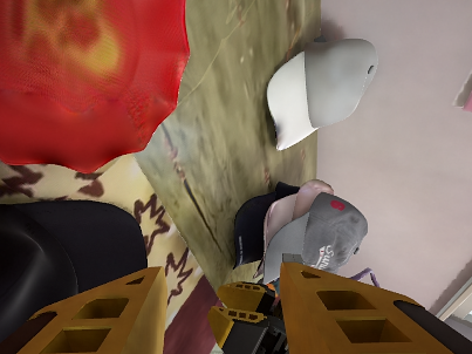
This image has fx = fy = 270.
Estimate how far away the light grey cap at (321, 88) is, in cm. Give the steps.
Physical span ≈ 14.4 cm
Edge pixels: (302, 51), (338, 121)
Span in pixels = √((338 − 302)² + (121 − 51)²) = 79 px
Distance from the camera = focal length × physical span ÷ span in pixels = 270 × 14.4 ÷ 79 = 49.2 cm
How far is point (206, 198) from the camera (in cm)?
41.2
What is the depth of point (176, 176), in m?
0.343
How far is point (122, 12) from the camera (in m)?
0.226
